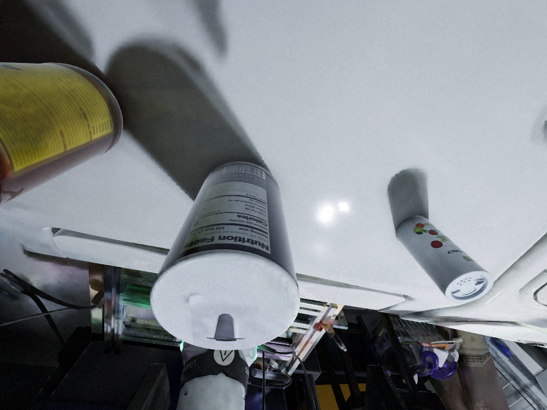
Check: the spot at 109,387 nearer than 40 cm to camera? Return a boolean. false
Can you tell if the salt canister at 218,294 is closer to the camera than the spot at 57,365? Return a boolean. true
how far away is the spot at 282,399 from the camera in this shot 64.7 cm
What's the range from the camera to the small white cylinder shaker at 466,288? 21.3 cm
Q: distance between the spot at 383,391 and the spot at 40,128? 20.1 cm
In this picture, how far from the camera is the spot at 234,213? 14.8 cm
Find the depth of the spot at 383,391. 8.7 cm
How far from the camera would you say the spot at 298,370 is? 70.8 cm
